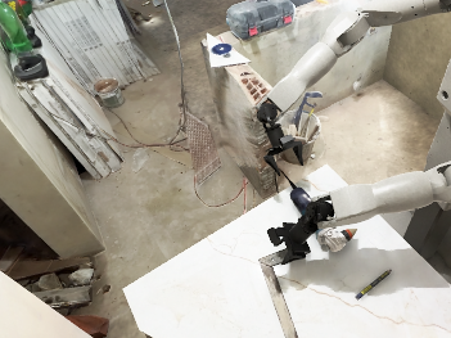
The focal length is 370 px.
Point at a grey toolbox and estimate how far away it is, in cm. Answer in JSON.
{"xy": [246, 14], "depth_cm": 200.0}
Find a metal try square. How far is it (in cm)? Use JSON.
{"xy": [283, 318], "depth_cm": 110.0}
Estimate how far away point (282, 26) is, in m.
2.150
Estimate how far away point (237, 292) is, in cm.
115.8
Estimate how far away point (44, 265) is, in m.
2.012
